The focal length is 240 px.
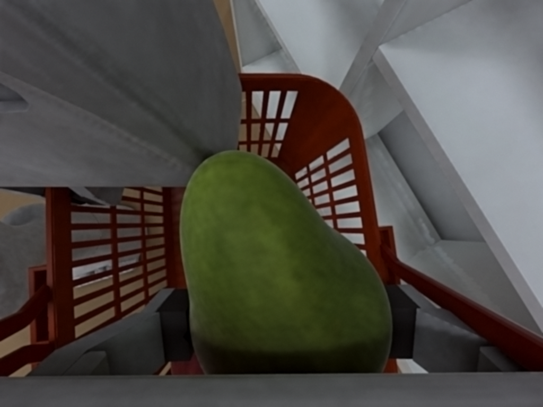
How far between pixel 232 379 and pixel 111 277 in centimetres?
66.9

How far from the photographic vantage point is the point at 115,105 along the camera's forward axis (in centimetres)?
3.5

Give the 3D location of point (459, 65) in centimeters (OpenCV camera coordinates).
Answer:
(12.7, -9.3, 16.0)

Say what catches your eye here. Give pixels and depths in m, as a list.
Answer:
- red plastic basket (311, 140): 0.177 m
- green pear (280, 255): 0.046 m

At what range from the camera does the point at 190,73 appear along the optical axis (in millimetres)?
46

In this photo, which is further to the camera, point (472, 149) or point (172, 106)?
point (472, 149)

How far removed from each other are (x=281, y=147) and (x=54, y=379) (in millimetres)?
189

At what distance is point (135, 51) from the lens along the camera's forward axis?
0.034 m

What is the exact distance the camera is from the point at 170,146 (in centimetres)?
4.7

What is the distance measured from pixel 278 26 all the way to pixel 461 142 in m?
0.252

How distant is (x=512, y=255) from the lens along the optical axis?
146 mm

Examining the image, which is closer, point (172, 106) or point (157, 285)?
point (172, 106)

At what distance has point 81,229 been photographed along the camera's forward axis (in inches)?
4.97

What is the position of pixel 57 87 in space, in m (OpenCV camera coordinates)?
(-0.028, -0.015, 0.031)

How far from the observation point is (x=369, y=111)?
31.4 centimetres

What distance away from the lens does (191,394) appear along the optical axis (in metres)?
0.037

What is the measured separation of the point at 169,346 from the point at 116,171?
56 mm

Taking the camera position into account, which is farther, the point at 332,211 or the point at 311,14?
the point at 311,14
